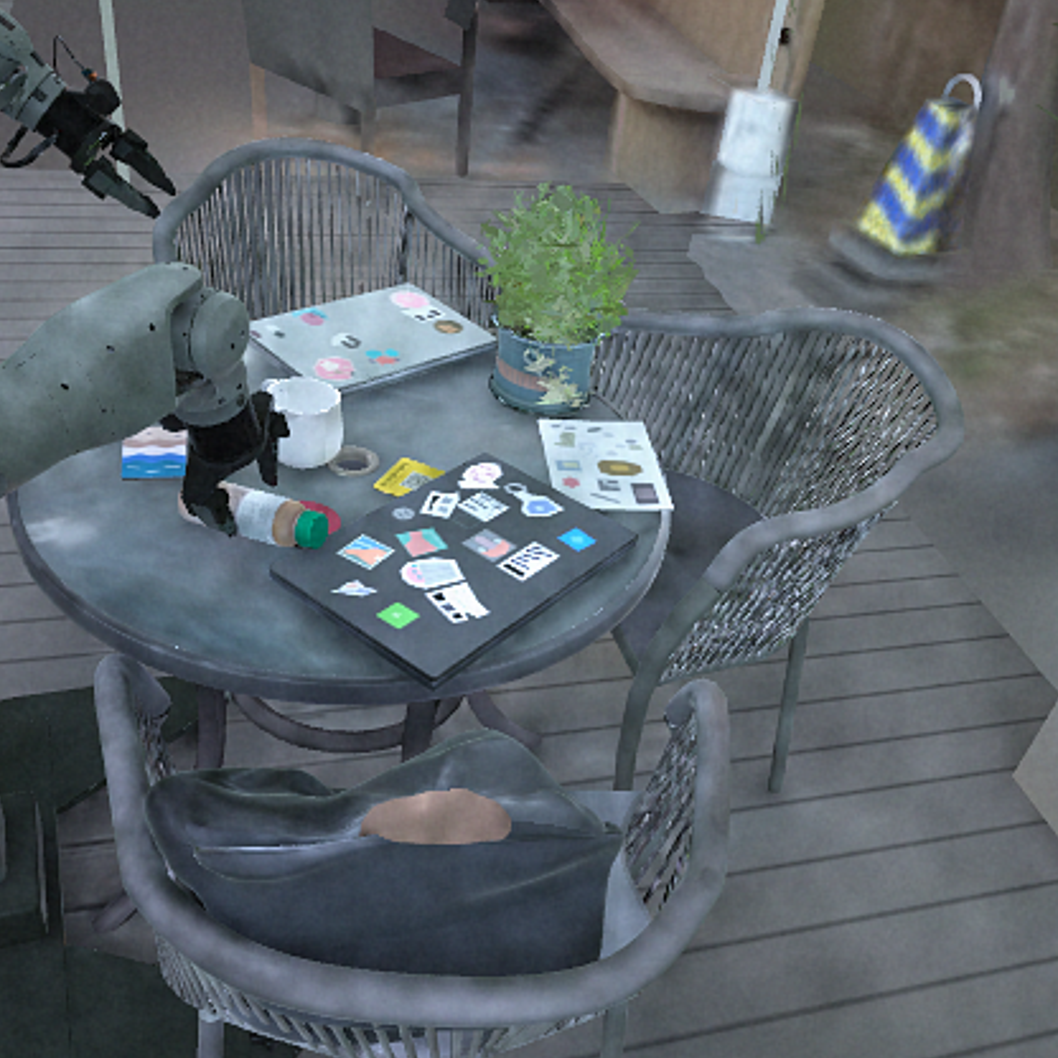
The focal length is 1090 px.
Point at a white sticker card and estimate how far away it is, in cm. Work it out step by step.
Location: (616, 469)
Edges: (547, 465), (658, 465)
Apparent size = 658 - 547 = 111 px
Real size ~ 15.1 cm
Distance = focal length * real size / apparent size = 1090 * 15.1 / 111 = 148.3 cm
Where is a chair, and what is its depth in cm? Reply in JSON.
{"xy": [731, 576], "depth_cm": 142.2}
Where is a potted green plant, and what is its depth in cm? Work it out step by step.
Location: (545, 265)
Edges: (493, 304), (625, 292)
Apparent size = sqrt((625 - 493)**2 + (304 - 292)**2) = 133 px
Real size ~ 18.0 cm
Distance = focal length * real size / apparent size = 1090 * 18.0 / 133 = 147.5 cm
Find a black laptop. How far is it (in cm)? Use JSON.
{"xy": [471, 558], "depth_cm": 121.0}
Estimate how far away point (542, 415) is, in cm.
151.1
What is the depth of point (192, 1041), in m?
1.461
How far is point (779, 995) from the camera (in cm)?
168.2
